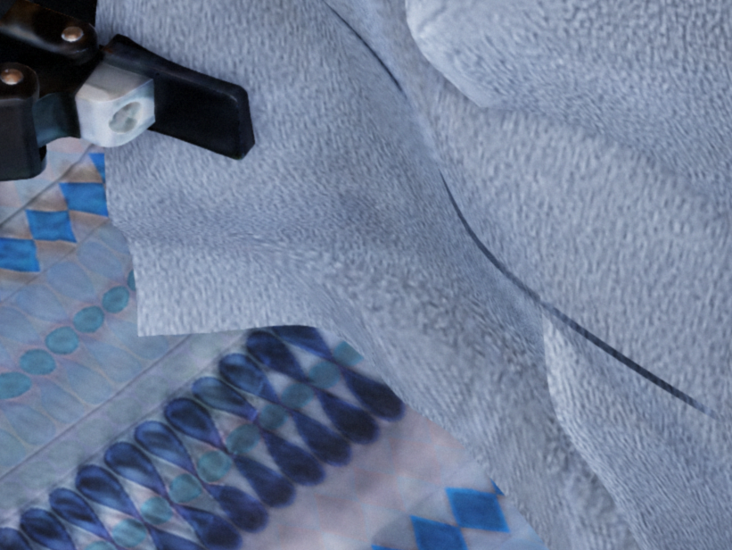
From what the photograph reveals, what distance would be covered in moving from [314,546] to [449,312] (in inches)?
34.02

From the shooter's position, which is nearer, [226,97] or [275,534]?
[226,97]

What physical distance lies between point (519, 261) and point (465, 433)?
17.5cm

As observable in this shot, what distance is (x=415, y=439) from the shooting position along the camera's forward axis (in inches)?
70.28

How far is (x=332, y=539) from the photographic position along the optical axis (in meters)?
1.75

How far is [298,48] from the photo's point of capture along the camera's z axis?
0.81 m

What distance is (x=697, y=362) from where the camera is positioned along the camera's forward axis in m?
0.72

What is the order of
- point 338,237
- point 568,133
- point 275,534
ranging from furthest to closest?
1. point 275,534
2. point 338,237
3. point 568,133

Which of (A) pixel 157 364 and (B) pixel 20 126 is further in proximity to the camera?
(A) pixel 157 364

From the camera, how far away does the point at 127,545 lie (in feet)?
5.76

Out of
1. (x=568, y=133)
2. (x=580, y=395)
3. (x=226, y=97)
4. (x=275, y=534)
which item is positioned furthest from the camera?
(x=275, y=534)

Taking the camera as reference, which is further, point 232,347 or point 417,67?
point 232,347

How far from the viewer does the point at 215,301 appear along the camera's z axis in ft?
3.05

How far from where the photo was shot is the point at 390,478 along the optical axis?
1.77 metres

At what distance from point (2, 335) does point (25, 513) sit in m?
0.12

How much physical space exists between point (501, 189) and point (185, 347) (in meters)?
1.12

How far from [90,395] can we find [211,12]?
1.01 meters

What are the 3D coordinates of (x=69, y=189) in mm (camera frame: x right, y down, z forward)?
(-160, -46, 1923)

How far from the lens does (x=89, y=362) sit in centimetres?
183.7

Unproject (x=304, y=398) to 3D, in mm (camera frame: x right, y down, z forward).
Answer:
(-31, 62, 1810)

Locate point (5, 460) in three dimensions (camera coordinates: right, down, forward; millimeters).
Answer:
(-181, 93, 1795)

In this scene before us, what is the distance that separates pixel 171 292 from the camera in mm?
929

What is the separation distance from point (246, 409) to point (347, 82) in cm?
100.8
